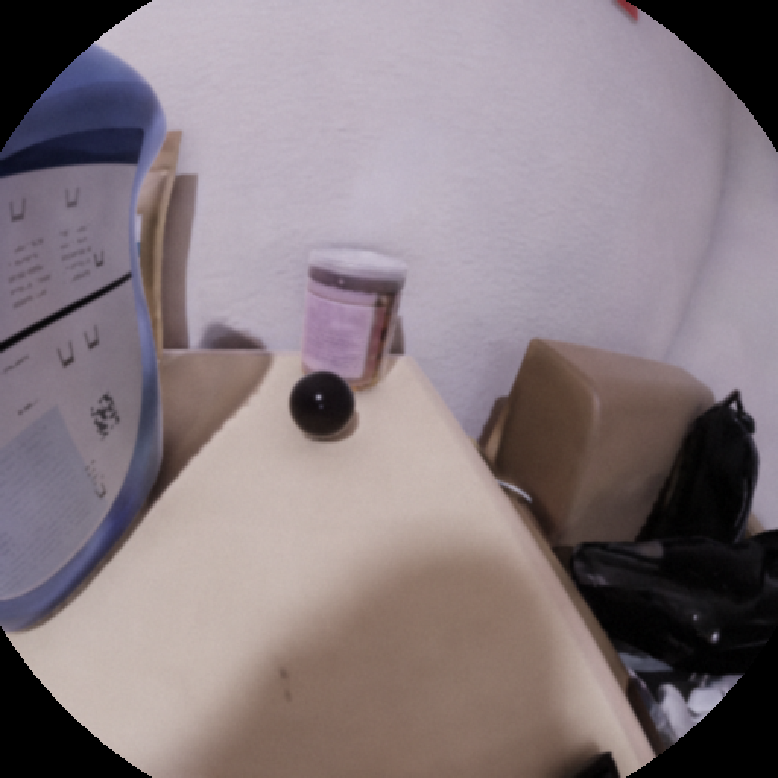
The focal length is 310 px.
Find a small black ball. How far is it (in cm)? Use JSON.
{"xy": [324, 391], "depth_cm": 20.3}
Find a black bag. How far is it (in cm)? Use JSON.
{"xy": [710, 453], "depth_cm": 27.9}
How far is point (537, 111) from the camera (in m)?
0.24
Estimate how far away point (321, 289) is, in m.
0.23
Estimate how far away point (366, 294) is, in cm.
23.5
